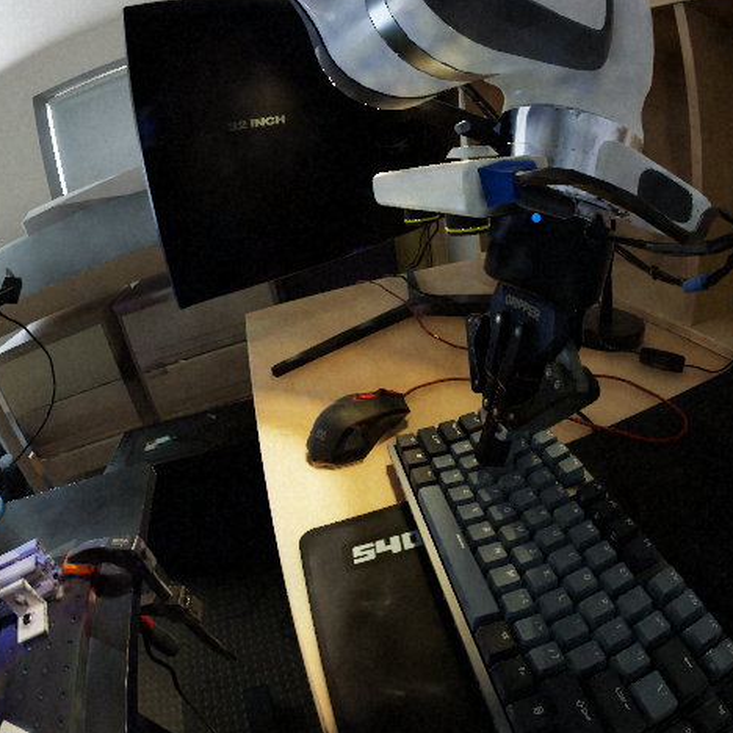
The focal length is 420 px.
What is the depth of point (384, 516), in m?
0.316
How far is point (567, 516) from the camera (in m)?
0.241
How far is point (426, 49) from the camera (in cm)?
14.9
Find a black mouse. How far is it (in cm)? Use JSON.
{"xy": [356, 439], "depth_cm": 38.3}
